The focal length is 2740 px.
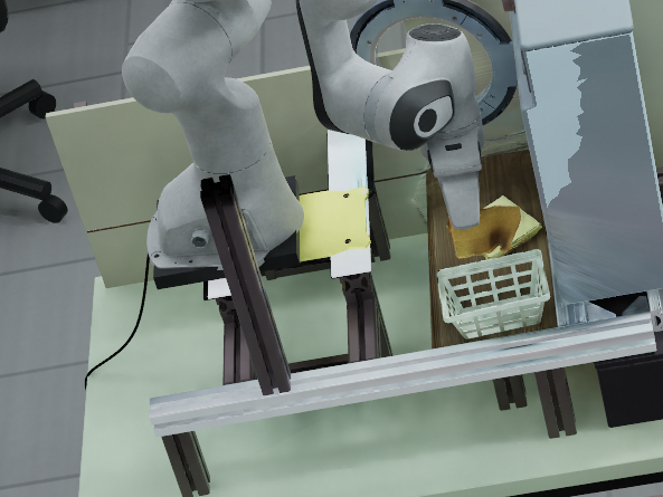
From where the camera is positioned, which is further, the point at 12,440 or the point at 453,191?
the point at 12,440

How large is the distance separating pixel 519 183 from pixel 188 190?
0.516 m

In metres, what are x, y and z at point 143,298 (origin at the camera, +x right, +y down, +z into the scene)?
(-0.271, 0.073, 3.960)

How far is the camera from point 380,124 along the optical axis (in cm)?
353.2

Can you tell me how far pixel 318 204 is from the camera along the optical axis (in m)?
3.877

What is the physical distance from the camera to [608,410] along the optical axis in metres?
3.730

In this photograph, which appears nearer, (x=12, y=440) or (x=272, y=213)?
(x=272, y=213)

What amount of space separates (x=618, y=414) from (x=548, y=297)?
19.3cm

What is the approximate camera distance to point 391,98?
352.2cm

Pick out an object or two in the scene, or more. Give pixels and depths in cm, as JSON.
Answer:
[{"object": "orange cloth", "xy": [498, 229], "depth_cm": 374.3}, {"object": "white plastic basket", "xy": [523, 306], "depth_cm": 378.0}]

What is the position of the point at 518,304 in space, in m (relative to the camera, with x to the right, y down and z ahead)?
(0.252, 0.075, 3.697)

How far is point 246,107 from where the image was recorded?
3667 mm

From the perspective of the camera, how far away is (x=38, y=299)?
540.0 centimetres

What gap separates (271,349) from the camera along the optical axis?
364.7 cm

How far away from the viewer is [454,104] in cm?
357.3

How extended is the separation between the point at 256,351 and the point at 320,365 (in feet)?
0.930

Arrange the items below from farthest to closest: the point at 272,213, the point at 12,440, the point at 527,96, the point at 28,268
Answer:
the point at 28,268 → the point at 12,440 → the point at 272,213 → the point at 527,96

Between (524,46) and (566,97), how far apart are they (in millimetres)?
98
